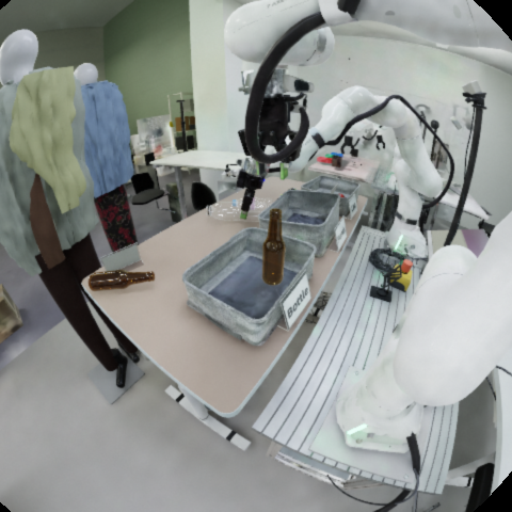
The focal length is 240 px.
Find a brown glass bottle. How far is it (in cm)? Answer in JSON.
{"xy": [271, 275], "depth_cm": 56.7}
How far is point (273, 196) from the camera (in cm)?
111.0
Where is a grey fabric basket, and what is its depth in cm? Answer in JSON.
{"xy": [245, 294], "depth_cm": 56.5}
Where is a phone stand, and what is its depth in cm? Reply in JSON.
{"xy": [381, 293], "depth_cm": 72.1}
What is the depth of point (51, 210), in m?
0.644
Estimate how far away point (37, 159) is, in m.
0.496
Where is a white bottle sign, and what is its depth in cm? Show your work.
Position in the image: (299, 296)
Endpoints: (277, 326), (308, 280)
Size in pixels = √((308 - 277)² + (326 - 280)²) = 55 px
Physical size ≈ 12.5 cm
Distance = focal length · physical size / size in pixels = 240 · 12.5 / 55 = 54.5 cm
